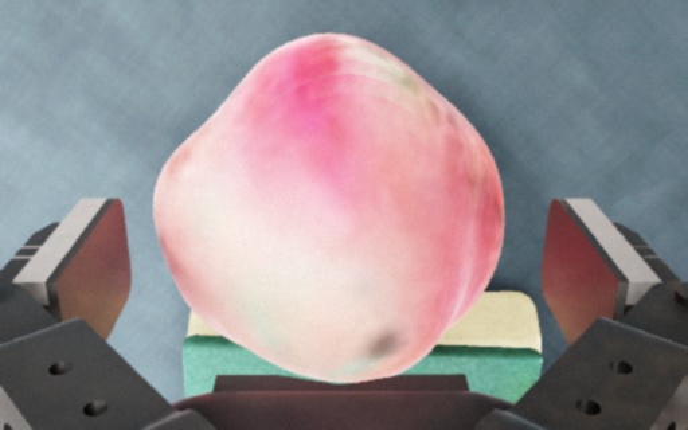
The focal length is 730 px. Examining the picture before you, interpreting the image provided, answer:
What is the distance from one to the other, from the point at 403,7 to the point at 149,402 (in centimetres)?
13.5

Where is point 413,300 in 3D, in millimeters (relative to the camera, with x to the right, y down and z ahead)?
(12, 15, 129)

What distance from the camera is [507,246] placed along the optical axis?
21.0 cm

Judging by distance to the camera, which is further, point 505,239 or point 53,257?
point 505,239

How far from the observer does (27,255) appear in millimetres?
126

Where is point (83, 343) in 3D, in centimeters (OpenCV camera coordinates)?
(-3.0, 1.5, 8.4)

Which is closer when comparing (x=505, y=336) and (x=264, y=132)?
(x=264, y=132)

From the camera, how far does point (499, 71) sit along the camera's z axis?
0.625ft

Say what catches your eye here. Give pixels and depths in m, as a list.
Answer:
- pink peach (354, 235): 0.123 m

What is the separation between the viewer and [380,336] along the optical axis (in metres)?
0.129

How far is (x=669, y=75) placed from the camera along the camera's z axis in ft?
0.630

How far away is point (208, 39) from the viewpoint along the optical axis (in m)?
0.186

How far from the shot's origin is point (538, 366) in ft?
0.631

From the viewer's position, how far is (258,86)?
5.20 inches

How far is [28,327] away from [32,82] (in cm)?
11.2

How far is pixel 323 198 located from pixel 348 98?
0.017 m

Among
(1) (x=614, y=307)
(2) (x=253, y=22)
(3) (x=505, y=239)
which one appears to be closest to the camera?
(1) (x=614, y=307)

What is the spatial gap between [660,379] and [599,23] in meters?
0.131
